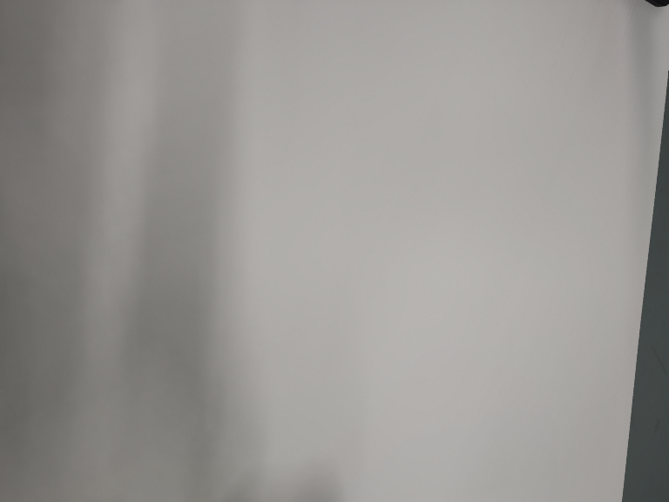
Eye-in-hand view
Input: The spot at pixel x=431, y=44 is how far from the camera? Give it in centimeters.
Output: 24.7cm.
Input: What's the range from the camera to the spot at pixel x=215, y=338? Give it in centimeters.
Output: 19.5cm.
Input: Of the spot at pixel x=461, y=73 and the spot at pixel x=627, y=213, which lies nearer to the camera?
Output: The spot at pixel x=461, y=73.
Input: If I'm looking through this camera, how far away is the spot at pixel x=188, y=26? Give it in centimeters.
Output: 18.0cm.
Input: how far away is the spot at pixel x=450, y=105 from the camera in this shot
Give it in centimeters.
Output: 25.7cm.
Input: How far does the spot at pixel x=516, y=425 lie from the point of view of this shot? Give it in centimeters.
Output: 31.0cm.
